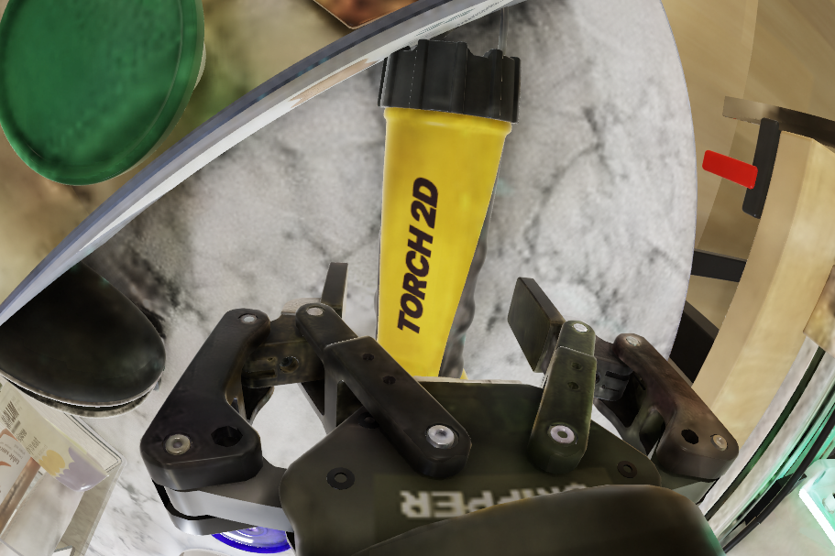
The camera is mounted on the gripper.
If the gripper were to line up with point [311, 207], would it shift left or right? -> Measured against the claw, point [311, 207] lies left.
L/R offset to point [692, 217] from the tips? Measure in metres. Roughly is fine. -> Lining my fingers up with point [692, 217] takes a sideways move of 0.16 m right.
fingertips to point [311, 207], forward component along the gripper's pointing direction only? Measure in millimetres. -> Ignoring sideways offset, point [311, 207] is ahead of the fingertips along the gripper's pointing direction by 34 mm.
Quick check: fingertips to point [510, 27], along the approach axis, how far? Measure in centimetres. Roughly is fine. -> The axial distance from the jaws to point [510, 27] is 3 cm.
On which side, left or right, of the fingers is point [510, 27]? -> Relative to the gripper, point [510, 27] is on the right.
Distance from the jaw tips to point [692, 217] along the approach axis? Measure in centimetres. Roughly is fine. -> Counting only the direction the gripper points, point [692, 217] is ahead of the jaw tips by 3 cm.
